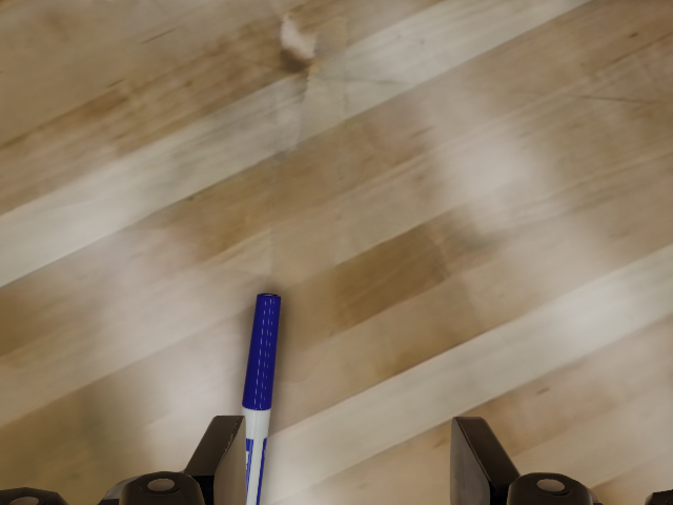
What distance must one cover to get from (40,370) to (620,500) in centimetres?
24.9

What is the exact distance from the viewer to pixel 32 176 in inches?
11.21

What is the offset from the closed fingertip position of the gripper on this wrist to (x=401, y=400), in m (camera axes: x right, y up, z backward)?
(0.024, -0.017, -0.135)

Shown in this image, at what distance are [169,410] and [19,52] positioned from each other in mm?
161

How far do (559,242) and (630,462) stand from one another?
0.318ft

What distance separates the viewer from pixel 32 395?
11.28 inches

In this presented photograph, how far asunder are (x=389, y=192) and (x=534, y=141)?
0.064 metres

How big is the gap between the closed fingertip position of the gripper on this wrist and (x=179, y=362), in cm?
15.1

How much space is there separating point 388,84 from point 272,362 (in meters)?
0.123

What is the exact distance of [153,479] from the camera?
10.6 centimetres

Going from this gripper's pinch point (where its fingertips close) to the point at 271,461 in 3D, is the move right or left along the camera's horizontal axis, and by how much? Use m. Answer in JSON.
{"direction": "left", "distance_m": 0.030}

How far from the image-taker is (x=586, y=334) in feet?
0.940

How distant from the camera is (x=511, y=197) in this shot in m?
0.285

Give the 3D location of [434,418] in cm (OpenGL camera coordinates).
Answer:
(4.1, -6.9, -28.7)

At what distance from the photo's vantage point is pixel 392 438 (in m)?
0.287

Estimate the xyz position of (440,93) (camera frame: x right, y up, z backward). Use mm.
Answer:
(43, 66, -284)

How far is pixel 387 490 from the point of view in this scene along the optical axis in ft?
0.944

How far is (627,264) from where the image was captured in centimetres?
28.6

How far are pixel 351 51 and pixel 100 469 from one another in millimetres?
203

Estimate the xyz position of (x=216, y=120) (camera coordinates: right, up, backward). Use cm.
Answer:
(-5.0, 5.5, -28.4)

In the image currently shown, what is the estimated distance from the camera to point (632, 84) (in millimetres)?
284

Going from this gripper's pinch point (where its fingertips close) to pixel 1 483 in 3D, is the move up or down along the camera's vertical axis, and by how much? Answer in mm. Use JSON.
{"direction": "down", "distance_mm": 52}
